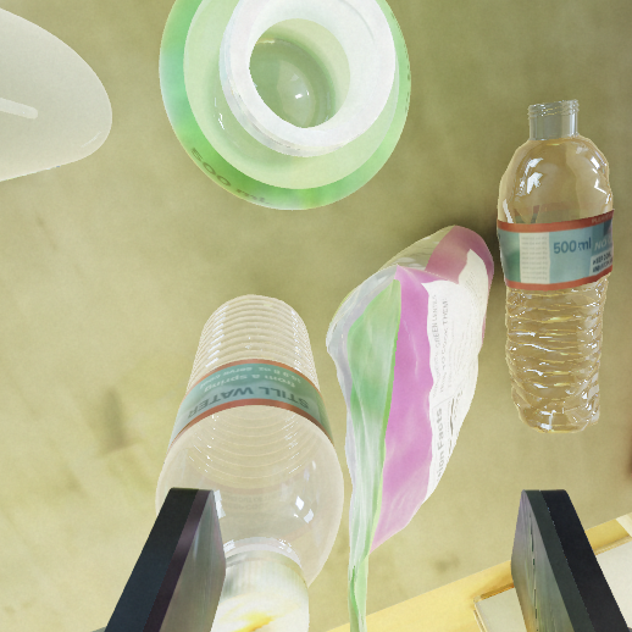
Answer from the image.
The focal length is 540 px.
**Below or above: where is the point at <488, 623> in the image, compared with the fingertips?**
below

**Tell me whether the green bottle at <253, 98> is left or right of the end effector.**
left

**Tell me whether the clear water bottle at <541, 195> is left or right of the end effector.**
right

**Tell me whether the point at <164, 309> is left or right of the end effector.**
left

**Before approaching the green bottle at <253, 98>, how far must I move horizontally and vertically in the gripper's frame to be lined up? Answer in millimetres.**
left by 18 millimetres and up by 69 millimetres

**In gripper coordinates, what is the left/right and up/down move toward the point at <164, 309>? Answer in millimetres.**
left by 115 millimetres and down by 56 millimetres

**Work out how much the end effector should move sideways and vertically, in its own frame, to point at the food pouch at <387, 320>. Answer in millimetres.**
right by 4 millimetres and up by 20 millimetres

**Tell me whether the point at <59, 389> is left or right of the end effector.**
left

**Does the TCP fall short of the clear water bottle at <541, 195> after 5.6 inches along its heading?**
yep

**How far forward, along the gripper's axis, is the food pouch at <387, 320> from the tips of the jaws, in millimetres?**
37 millimetres

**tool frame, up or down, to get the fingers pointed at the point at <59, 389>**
down

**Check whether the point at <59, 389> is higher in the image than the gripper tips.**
yep

